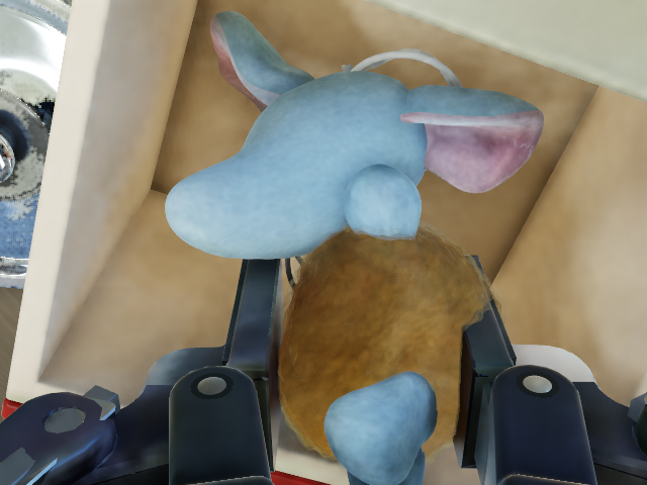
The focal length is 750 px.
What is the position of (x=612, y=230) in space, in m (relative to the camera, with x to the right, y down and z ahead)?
(0.062, -0.003, 0.162)

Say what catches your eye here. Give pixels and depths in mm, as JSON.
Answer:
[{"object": "plush toy", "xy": [370, 238], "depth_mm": 125}]

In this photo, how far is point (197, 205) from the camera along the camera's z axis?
0.121 meters

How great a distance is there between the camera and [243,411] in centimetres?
9.9

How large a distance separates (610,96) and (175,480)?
0.473 feet

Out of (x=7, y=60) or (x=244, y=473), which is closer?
(x=244, y=473)

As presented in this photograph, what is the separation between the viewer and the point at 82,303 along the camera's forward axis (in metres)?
0.159

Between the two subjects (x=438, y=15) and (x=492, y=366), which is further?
(x=492, y=366)

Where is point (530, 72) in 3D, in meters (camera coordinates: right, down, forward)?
(0.053, -0.043, 0.191)

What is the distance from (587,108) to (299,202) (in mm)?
102

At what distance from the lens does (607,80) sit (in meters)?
0.094

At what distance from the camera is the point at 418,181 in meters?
0.140

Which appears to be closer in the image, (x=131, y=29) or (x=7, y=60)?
(x=131, y=29)

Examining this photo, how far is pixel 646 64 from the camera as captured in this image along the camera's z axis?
0.304 feet

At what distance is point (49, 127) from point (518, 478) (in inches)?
6.82

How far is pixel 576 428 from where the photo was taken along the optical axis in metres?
0.096

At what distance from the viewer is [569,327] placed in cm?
16.6

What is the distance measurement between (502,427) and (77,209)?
0.251 ft
